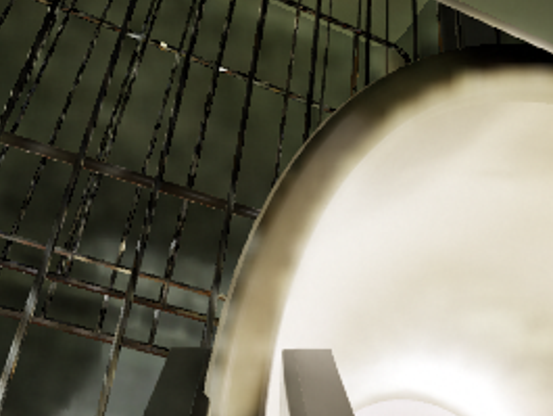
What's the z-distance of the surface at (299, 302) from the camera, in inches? around 5.6 inches
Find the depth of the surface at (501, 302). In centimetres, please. around 17.7 centimetres
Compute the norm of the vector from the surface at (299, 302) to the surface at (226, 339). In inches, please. around 3.2 inches
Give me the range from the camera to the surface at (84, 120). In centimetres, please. around 52.6 centimetres
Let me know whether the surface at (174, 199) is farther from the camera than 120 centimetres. no
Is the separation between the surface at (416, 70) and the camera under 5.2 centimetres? no
